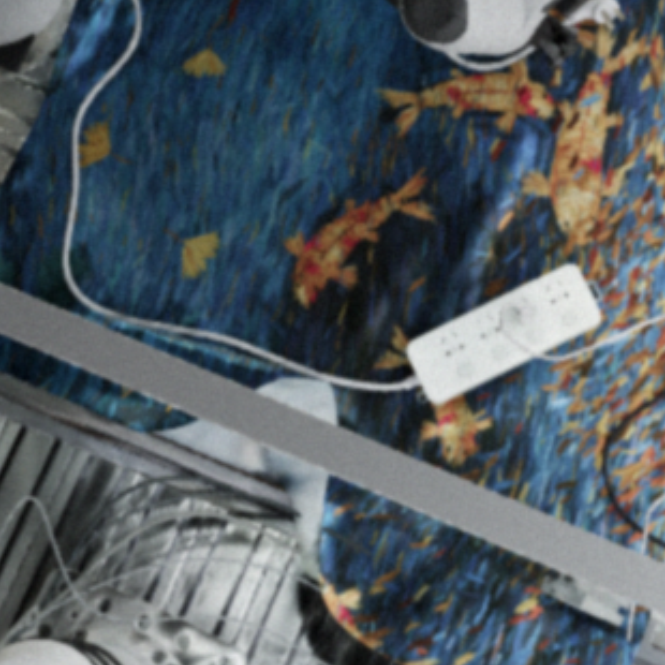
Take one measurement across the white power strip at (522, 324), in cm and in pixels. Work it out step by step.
True span ≈ 23.5 cm
Edge pixels: (403, 384), (597, 287)
Apparent span = √((597 - 403)² + (384 - 287)²) = 217 px
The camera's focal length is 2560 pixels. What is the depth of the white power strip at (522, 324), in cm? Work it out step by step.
Depth = focal length × true span / apparent span = 2560 × 23.5 / 217 = 277.2 cm
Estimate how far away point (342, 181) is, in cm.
284.1
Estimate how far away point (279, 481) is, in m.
2.699
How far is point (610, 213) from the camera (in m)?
2.824
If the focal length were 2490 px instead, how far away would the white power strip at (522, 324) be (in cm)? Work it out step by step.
Depth = focal length × true span / apparent span = 2490 × 23.5 / 217 = 269.7 cm
